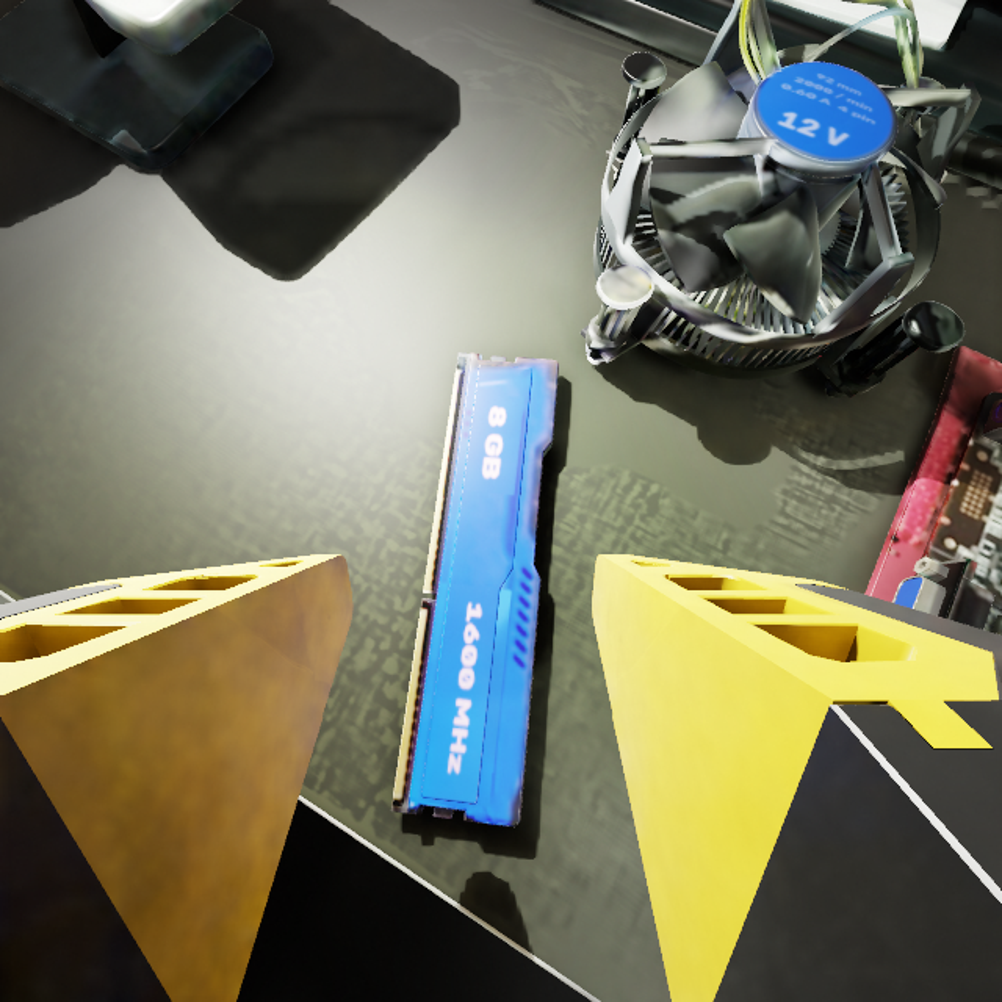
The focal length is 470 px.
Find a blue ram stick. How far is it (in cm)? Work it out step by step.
Pixel: (468, 645)
Endpoints: (456, 809), (515, 358)
Size in the image = √((515 - 456)² + (809 - 358)²) = 455 px
Real size ≈ 12.8 cm
Depth = focal length · real size / size in the image = 470 · 12.8 / 455 = 13.2 cm
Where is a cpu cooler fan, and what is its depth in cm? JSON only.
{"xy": [810, 266], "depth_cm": 11.8}
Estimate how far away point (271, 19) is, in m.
0.201
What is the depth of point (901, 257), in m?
0.100
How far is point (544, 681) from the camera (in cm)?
13.1
